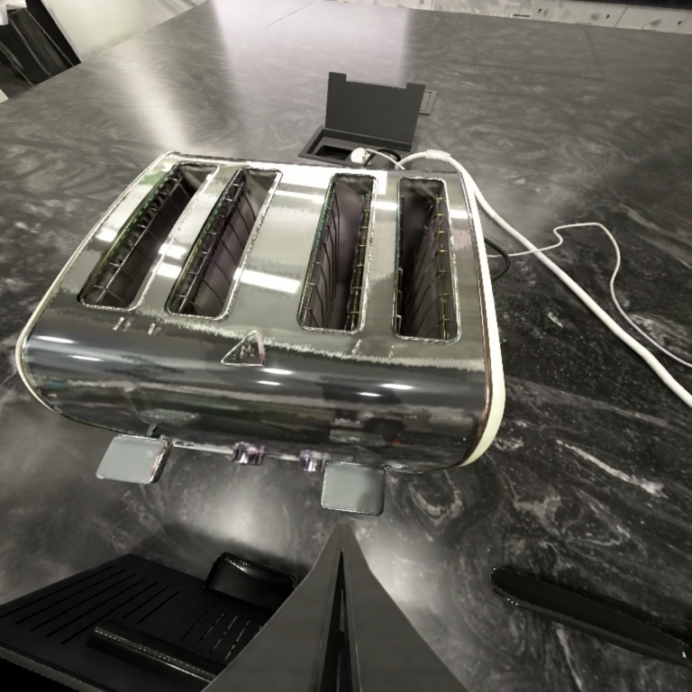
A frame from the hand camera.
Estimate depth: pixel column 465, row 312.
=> 132 mm
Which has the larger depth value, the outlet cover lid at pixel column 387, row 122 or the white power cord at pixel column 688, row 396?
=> The outlet cover lid
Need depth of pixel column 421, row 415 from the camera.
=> 120 mm
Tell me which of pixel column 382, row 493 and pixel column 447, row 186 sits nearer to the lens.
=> Pixel column 382, row 493
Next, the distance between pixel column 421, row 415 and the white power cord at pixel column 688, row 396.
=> 387 mm
